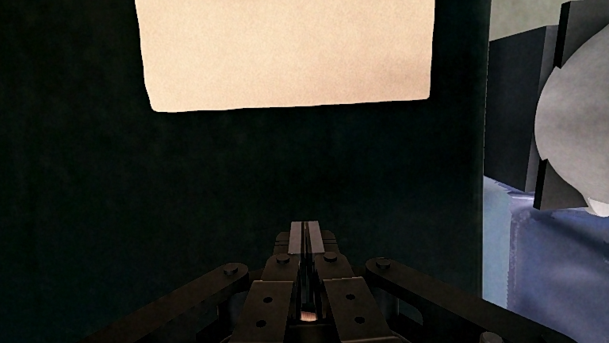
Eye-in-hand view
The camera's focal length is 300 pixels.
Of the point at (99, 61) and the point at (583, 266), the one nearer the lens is the point at (99, 61).
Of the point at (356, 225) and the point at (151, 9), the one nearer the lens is the point at (151, 9).
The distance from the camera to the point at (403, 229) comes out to 276 mm.
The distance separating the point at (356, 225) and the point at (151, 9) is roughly 235 mm.
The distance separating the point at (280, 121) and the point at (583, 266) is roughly 378 mm.
